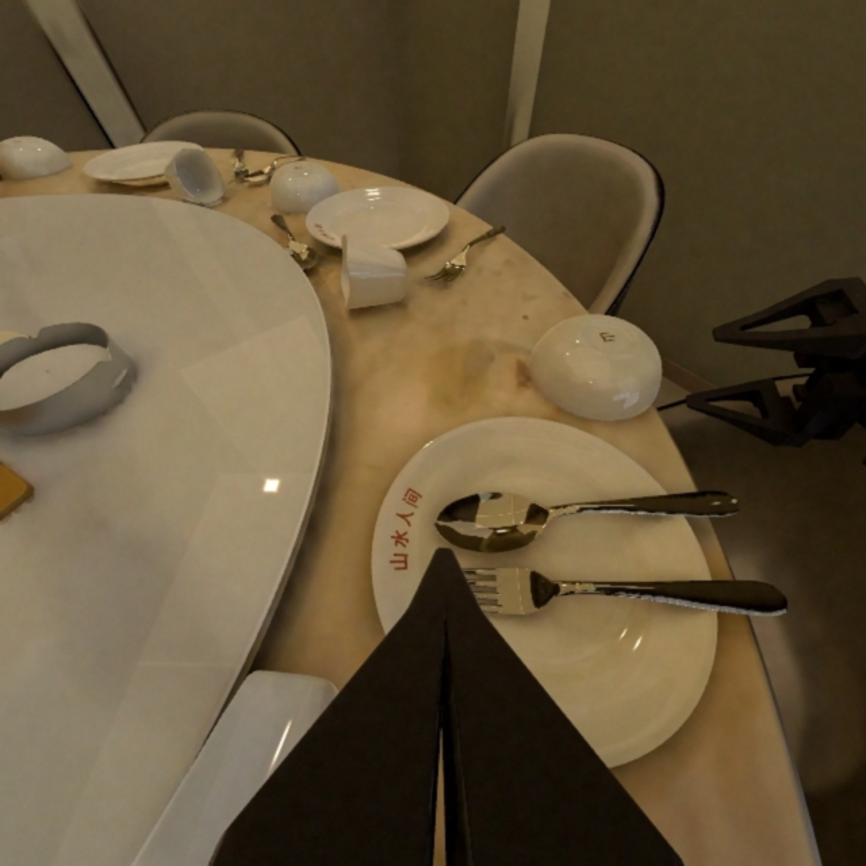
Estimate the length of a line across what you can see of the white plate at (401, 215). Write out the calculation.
True span ≈ 20.3 cm
Opposite edges: (305, 218), (448, 218)
Apparent span = 448 - 305 = 143 px
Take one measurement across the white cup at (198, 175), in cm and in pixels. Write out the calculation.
True span ≈ 7.8 cm
Opposite edges: (174, 190), (215, 165)
Apparent span = √((215 - 174)² + (190 - 165)²) = 48 px
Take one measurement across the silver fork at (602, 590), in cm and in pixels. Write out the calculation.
True span ≈ 16.1 cm
Opposite edges: (496, 590), (780, 592)
Apparent span = √((780 - 496)² + (592 - 590)²) = 284 px
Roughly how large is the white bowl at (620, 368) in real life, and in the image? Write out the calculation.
True span ≈ 9.8 cm
Opposite edges: (595, 313), (595, 419)
Apparent span = 419 - 313 = 106 px
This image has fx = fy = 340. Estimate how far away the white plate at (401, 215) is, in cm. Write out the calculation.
Distance = focal length × true span / apparent span = 340 × 20.3 / 143 = 48.3 cm
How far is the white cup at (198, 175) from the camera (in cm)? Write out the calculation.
Distance = focal length × true span / apparent span = 340 × 7.8 / 48 = 55.2 cm
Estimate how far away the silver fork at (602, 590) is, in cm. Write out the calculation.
Distance = focal length × true span / apparent span = 340 × 16.1 / 284 = 19.3 cm
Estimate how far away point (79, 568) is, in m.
0.20
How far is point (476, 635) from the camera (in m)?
0.06
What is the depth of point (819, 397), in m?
0.26
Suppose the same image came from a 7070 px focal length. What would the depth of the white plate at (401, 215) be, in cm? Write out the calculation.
Distance = focal length × true span / apparent span = 7070 × 20.3 / 143 = 1003.6 cm
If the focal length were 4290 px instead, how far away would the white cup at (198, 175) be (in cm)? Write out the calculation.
Distance = focal length × true span / apparent span = 4290 × 7.8 / 48 = 697.1 cm
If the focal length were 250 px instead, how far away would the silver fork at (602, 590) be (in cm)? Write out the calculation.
Distance = focal length × true span / apparent span = 250 × 16.1 / 284 = 14.2 cm
